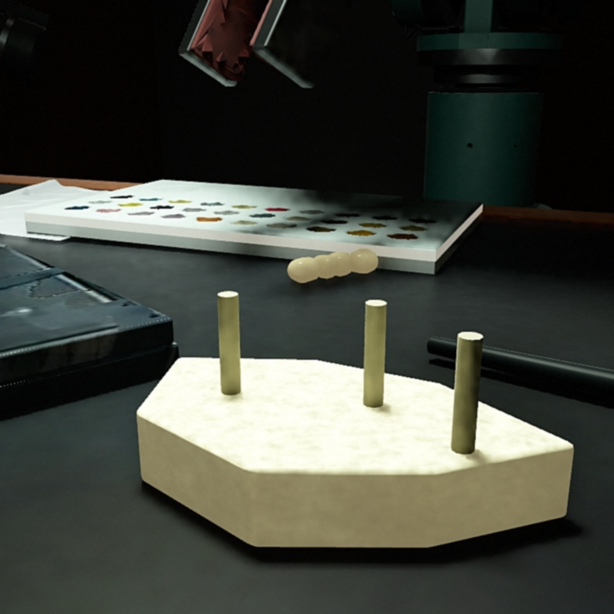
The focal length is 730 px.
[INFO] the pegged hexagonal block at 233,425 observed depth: 10 centimeters
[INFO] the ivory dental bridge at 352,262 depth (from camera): 22 centimeters
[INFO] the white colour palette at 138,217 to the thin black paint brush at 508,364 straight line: 16 centimeters
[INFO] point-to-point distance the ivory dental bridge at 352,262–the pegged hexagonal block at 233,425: 12 centimeters
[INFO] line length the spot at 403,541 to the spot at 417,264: 14 centimeters
